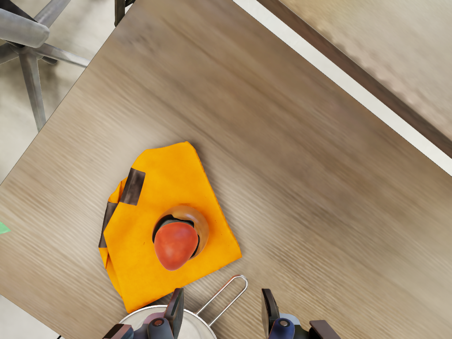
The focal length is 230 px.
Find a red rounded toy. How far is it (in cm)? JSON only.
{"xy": [172, 244], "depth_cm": 21.0}
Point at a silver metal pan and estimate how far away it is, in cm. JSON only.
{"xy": [193, 323], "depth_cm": 28.9}
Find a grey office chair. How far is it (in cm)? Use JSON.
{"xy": [28, 37], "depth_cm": 49.1}
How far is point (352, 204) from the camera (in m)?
0.289
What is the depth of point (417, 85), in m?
0.152
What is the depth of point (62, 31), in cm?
92.3
